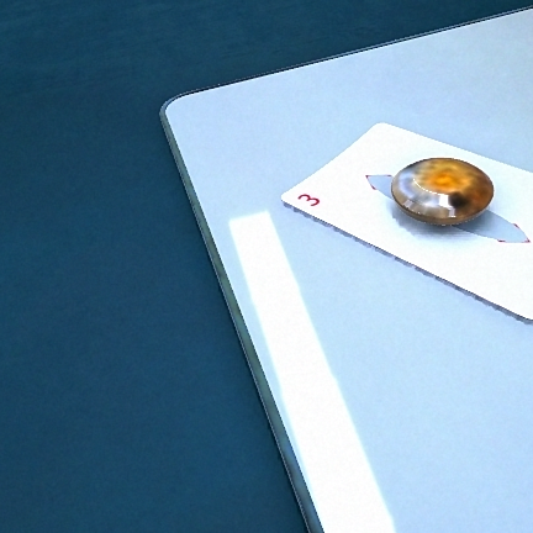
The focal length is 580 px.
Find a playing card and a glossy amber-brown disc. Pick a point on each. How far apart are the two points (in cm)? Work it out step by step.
Playing card: at (492, 273), depth ≈ 15.9 cm
Glossy amber-brown disc: at (468, 199), depth ≈ 16.7 cm
Offset across the image ≈ 2.2 cm
Depth offset = 16.7 − 15.9 = 0.8 cm
Total distance = √(offset across the image² + depth offset²) = √(2.2² + 0.8²) = 2.3 cm
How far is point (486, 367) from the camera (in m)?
0.139
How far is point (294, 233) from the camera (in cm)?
18.2
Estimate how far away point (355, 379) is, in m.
0.141
